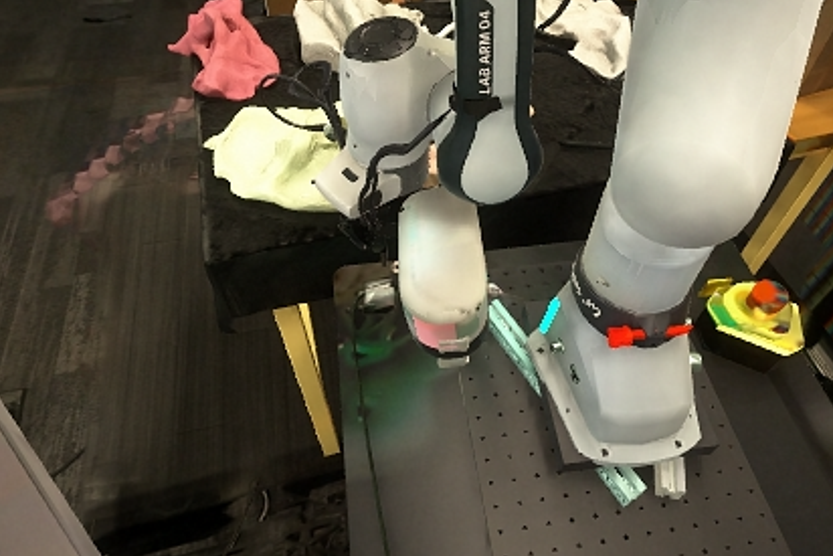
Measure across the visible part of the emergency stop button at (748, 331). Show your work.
Real span ≈ 11.0 cm
Edge pixels: (748, 283), (748, 367)
Span in pixels = 367 - 283 = 84 px
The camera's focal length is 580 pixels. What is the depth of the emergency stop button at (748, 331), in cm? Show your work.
Depth = focal length × real span / span in pixels = 580 × 11.0 / 84 = 76.0 cm
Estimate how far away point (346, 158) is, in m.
0.637
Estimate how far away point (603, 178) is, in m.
0.916
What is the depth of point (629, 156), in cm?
37.9
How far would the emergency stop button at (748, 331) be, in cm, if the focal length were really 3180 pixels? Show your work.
Depth = focal length × real span / span in pixels = 3180 × 11.0 / 84 = 416.4 cm
